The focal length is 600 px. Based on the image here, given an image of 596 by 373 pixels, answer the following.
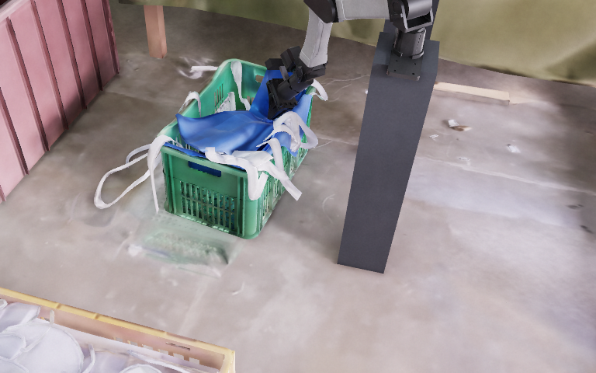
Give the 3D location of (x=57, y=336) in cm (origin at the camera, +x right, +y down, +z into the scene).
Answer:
(-50.3, 31.5, 125.2)

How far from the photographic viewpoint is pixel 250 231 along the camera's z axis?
5.960 feet

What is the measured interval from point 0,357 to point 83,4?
1.305 m

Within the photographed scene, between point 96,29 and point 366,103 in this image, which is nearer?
point 366,103

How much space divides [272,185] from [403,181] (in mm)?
473

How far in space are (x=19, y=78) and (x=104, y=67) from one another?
19.58 inches

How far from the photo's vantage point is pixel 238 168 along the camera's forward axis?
1647 mm

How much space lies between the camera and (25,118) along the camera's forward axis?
187.4 cm

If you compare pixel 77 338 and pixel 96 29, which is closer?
pixel 77 338

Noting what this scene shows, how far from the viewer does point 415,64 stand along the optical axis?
129.8 cm

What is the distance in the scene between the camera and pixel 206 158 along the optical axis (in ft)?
5.470

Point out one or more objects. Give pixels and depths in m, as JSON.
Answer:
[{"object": "blue fabric", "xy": [298, 109], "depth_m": 1.842}, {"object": "beige strip", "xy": [453, 88], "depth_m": 2.450}, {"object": "white strap", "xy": [98, 203], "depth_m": 1.864}]

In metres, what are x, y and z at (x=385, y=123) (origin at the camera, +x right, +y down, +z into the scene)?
(0.204, -0.148, 1.399)

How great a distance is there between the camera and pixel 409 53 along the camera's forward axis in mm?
1310

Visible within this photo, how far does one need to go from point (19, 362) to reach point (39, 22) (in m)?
1.079

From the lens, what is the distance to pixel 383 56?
1.321 meters

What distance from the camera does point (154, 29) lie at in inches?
95.01

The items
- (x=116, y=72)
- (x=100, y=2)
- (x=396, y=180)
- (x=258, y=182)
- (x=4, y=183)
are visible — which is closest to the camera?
(x=396, y=180)
